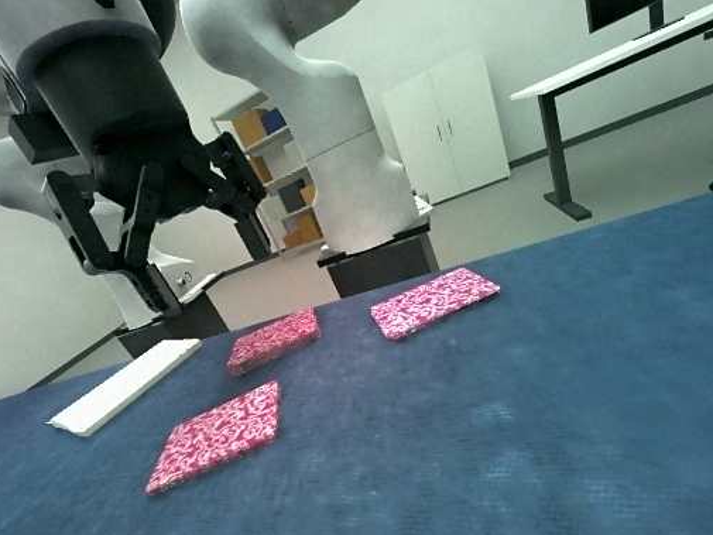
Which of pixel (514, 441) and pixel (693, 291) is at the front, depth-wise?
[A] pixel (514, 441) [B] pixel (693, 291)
[A]

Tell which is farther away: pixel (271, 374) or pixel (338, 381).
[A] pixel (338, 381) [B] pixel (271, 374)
[B]

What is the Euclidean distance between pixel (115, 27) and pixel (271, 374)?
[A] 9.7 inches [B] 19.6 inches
[A]

